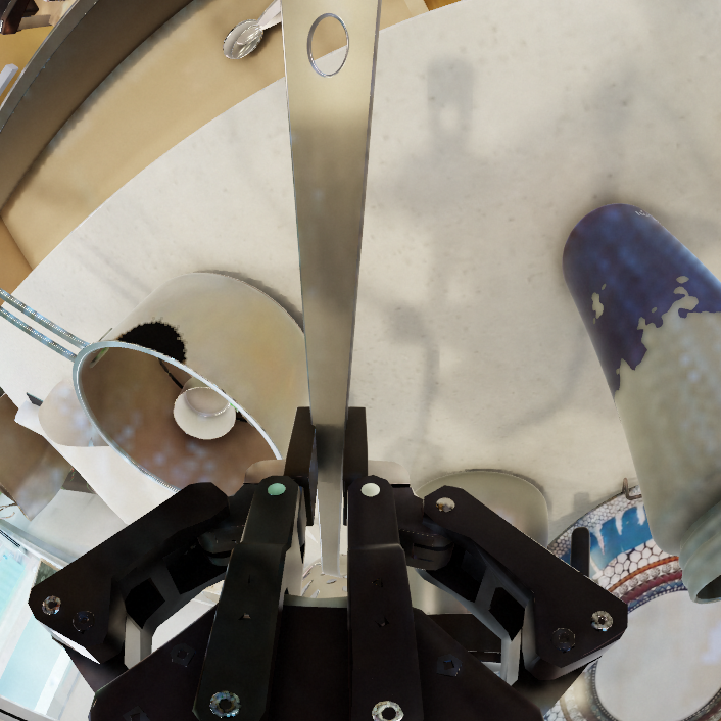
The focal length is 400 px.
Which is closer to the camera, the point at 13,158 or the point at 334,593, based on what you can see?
the point at 334,593

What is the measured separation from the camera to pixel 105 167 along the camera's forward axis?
41.3 centimetres

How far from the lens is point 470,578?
9.6cm

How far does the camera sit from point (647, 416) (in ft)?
0.366

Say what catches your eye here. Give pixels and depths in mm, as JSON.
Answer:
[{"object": "metal measuring spoons", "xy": [245, 34], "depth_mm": 280}, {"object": "blue gray bottle", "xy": [690, 401], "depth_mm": 94}, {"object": "metal utensil", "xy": [337, 154], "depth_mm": 83}]

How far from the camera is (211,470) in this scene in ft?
1.075

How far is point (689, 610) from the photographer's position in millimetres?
270

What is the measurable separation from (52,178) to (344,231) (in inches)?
24.15

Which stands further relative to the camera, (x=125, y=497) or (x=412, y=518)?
(x=125, y=497)

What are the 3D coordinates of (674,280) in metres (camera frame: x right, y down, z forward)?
(0.125, -0.029, 0.124)

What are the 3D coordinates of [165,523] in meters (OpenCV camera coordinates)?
(-0.047, 0.040, 0.085)

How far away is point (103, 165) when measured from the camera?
41.1 centimetres

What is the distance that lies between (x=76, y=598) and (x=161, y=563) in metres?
0.024

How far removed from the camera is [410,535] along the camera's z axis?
0.309ft

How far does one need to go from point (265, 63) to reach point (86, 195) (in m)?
0.329

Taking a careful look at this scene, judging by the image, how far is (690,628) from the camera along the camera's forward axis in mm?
260

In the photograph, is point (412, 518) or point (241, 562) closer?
point (241, 562)

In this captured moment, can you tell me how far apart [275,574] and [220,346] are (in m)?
0.171
